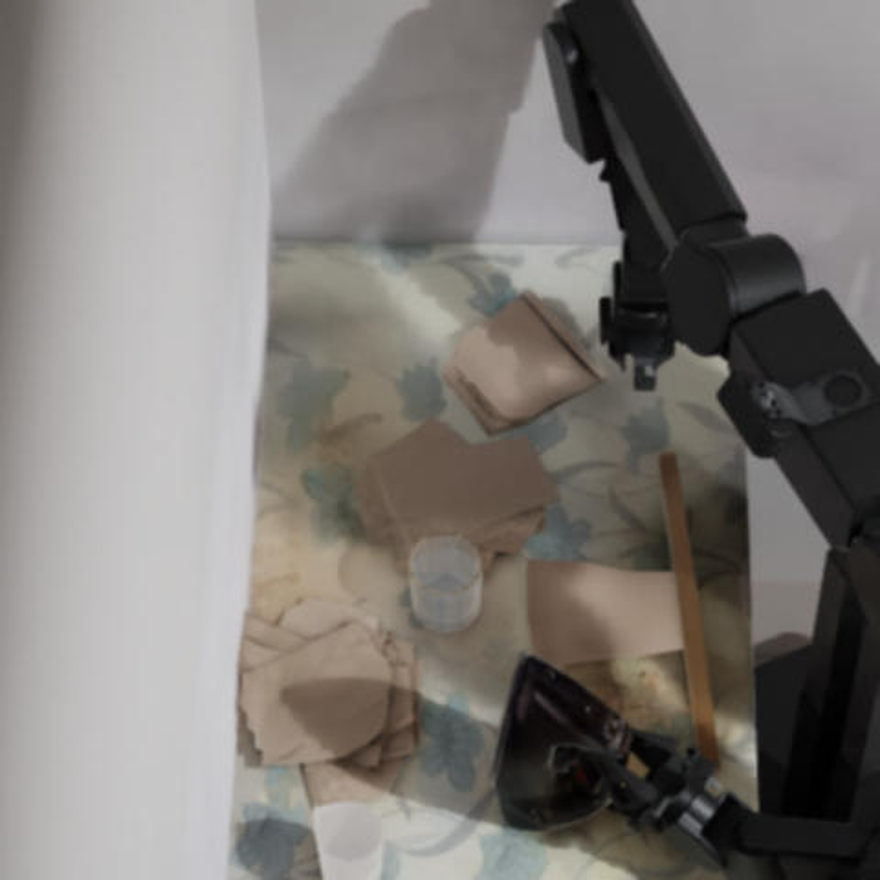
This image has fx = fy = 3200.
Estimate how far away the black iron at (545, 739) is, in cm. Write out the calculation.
Physical size ~ 15.0 cm
Edge pixels: (495, 745), (630, 729)
Size in the image = sqrt((630 - 495)**2 + (745 - 729)**2) = 136 px
Depth = focal length * physical size / size in the image = 3200 * 15.0 / 136 = 352.9 cm
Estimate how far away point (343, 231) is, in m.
4.171
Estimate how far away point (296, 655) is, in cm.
380.7
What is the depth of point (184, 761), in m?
3.151
